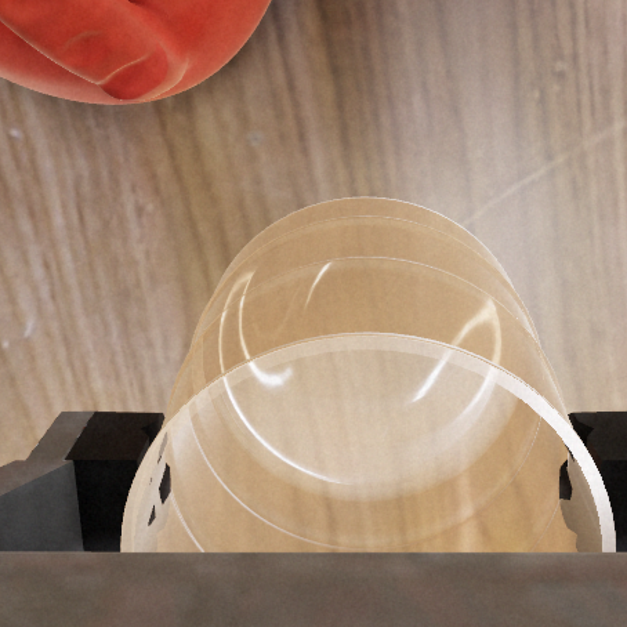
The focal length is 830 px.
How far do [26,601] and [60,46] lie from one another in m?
0.104

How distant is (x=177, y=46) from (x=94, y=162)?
7.8 cm

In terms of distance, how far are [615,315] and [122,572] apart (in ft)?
0.751

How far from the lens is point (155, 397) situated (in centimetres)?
28.1

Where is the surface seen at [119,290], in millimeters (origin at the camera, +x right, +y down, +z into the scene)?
(-63, -7, 270)

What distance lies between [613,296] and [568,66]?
75 millimetres

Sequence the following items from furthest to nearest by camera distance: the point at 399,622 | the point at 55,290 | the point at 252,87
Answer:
the point at 55,290 → the point at 252,87 → the point at 399,622

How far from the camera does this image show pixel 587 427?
114 millimetres

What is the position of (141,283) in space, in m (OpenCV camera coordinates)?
(-0.055, -0.010, 0.269)

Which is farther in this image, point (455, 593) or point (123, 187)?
point (123, 187)

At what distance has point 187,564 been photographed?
0.072 metres

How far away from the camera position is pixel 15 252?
267 mm

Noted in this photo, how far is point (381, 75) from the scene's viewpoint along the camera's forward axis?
246 millimetres

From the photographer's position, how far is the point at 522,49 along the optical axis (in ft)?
0.797

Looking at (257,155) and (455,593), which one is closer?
(455,593)

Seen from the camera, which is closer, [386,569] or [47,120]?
[386,569]

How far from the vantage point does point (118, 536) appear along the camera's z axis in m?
0.111

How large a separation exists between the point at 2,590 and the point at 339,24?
0.208 meters

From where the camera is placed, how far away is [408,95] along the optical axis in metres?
0.248

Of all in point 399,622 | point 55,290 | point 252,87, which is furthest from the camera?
point 55,290

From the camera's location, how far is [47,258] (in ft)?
0.876

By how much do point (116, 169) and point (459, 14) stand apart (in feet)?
0.373

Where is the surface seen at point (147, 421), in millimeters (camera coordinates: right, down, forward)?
(-23, 15, 117)
